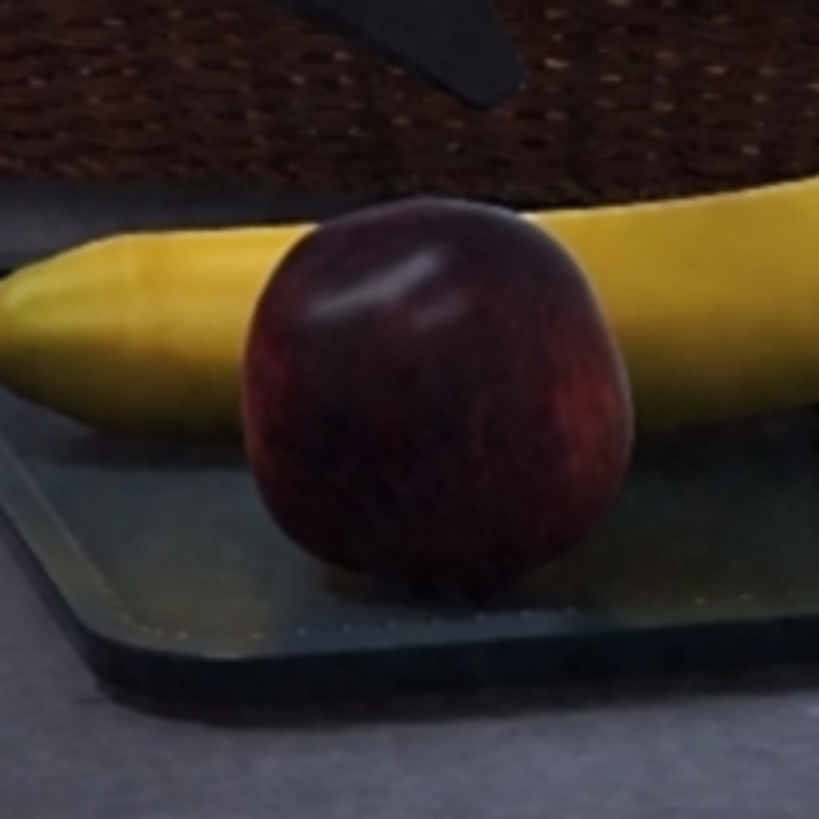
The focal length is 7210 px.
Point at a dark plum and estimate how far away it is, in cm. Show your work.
Pixel: (505, 442)
Edges: (414, 199), (457, 587)
Size in pixels = √((457 − 414)² + (587 − 199)²) = 390 px
Real size ≈ 6.3 cm
Distance = focal length × real size / size in pixels = 7210 × 6.3 / 390 = 116.5 cm
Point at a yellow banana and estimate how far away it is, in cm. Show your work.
Pixel: (698, 344)
Edges: (764, 189), (795, 405)
Size in pixels = √((795 − 764)² + (405 − 189)²) = 218 px
Real size ≈ 3.8 cm
Distance = focal length × real size / size in pixels = 7210 × 3.8 / 218 = 125.7 cm
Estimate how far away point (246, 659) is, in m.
1.126
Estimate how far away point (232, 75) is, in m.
1.455
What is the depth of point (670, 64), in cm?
143.7
